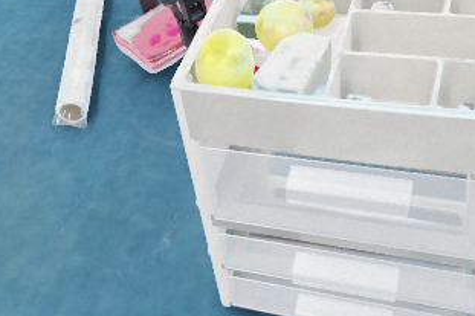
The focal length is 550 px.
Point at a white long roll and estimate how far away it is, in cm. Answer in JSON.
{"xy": [74, 95], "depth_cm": 62.4}
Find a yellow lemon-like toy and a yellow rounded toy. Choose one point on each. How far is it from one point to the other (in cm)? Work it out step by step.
Yellow lemon-like toy: pixel (225, 52), depth ≈ 29.4 cm
Yellow rounded toy: pixel (280, 26), depth ≈ 32.9 cm
Offset across the image ≈ 3.8 cm
Depth offset = 32.9 − 29.4 = 3.5 cm
Straight-line distance = √(offset across the image² + depth offset²) = √(3.8² + 3.5²) = 5.2 cm
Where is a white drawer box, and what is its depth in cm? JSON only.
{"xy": [400, 214], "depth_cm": 29.9}
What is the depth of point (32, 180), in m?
0.590
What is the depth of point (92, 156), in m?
0.605
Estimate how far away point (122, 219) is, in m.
0.544
